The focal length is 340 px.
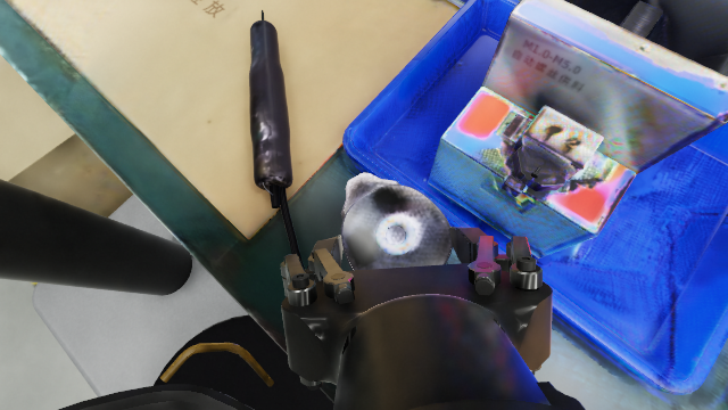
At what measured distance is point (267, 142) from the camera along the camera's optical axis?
32.0 centimetres

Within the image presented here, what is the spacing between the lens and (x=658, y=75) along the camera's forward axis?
0.596ft

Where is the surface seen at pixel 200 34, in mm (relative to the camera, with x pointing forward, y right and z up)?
(417, -200, 208)

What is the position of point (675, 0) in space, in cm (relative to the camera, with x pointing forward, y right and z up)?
(21.5, 19.6, 12.9)

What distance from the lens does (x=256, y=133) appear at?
1.066 feet

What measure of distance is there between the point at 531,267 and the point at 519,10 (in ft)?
0.545

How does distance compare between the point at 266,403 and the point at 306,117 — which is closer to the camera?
the point at 306,117

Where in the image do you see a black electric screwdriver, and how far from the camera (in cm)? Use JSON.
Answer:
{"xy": [266, 68], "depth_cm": 34.8}

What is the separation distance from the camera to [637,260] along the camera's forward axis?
0.981 ft

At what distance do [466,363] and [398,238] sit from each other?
0.155 m

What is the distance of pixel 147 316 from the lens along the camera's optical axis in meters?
0.801

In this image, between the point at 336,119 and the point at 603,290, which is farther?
the point at 336,119

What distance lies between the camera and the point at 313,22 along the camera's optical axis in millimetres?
410

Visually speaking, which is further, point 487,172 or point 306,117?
point 306,117

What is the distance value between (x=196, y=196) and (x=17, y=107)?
793mm

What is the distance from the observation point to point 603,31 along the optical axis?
7.59 inches

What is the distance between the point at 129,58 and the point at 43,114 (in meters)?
0.573

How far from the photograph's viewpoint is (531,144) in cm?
22.9
